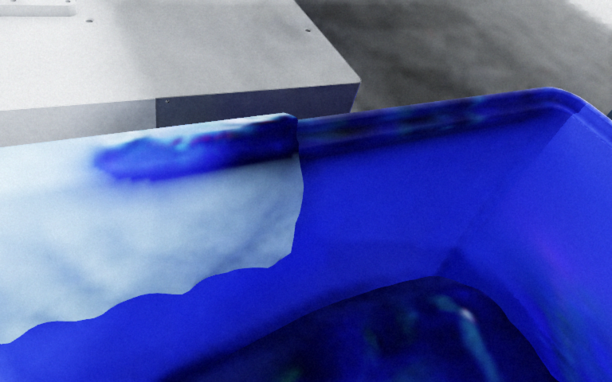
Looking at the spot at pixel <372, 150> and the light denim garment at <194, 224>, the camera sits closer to the light denim garment at <194, 224>.
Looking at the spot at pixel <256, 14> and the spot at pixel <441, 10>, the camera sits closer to the spot at pixel <256, 14>.
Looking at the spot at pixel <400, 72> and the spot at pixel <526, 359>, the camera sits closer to the spot at pixel <526, 359>.
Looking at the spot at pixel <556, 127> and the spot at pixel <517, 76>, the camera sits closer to the spot at pixel <556, 127>.
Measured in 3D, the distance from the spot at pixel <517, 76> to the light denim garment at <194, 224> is 1484 mm.
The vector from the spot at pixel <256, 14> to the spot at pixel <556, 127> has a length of 457 mm.
